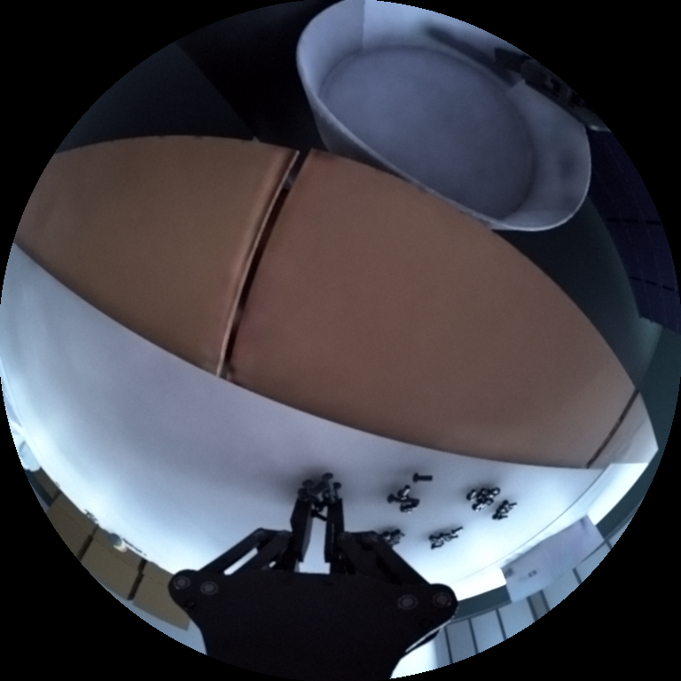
The spot at pixel x=344, y=333 or the spot at pixel x=554, y=276: which one is farther away from the camera?
The farther one is the spot at pixel x=554, y=276.

From this vantage point, how far off is the spot at pixel x=452, y=293 (inches)?
The spot at pixel x=452, y=293 sits about 2.8 inches away.

Between the spot at pixel x=234, y=434 and the spot at pixel x=382, y=252, which is further from where the shot was taken?
The spot at pixel x=234, y=434 is deeper.

The spot at pixel x=554, y=276 is how far from the spot at pixel x=468, y=151 (inches)?
Looks like 47.9 inches.

